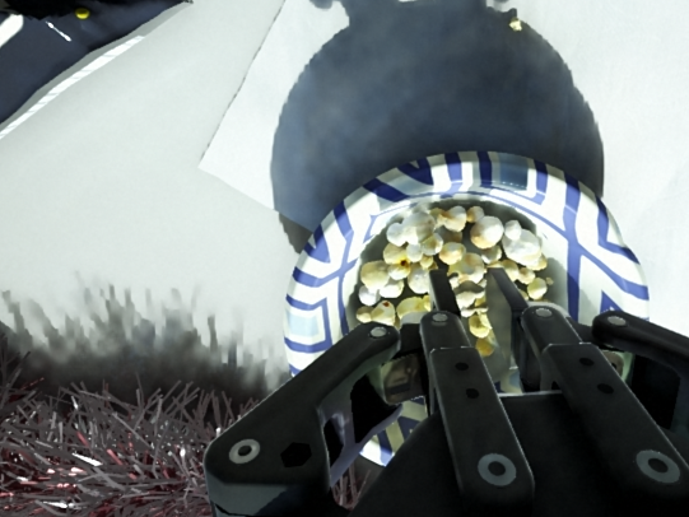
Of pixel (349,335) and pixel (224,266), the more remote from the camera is pixel (224,266).
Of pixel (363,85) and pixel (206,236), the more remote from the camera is pixel (206,236).
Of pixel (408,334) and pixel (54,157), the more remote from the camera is pixel (54,157).
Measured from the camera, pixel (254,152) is 7 inches away.
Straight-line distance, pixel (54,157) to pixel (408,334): 7 inches.
